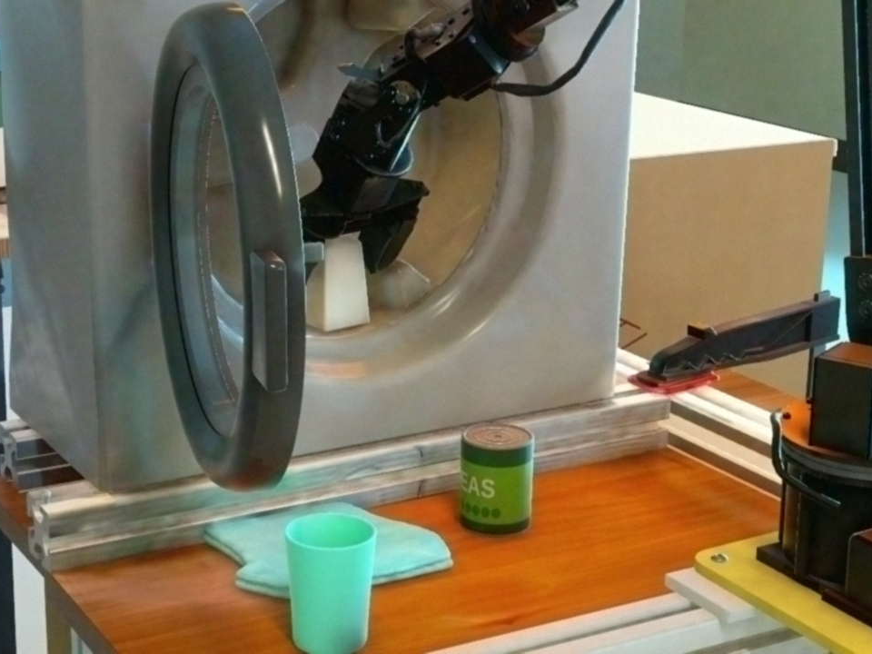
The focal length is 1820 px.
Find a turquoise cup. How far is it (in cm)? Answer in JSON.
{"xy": [339, 615], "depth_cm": 96.1}
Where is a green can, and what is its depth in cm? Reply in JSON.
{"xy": [485, 485], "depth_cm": 111.4}
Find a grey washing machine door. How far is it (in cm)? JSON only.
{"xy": [213, 305], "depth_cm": 97.4}
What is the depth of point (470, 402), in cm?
119.2
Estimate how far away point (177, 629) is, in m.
1.002
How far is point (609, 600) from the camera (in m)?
1.038
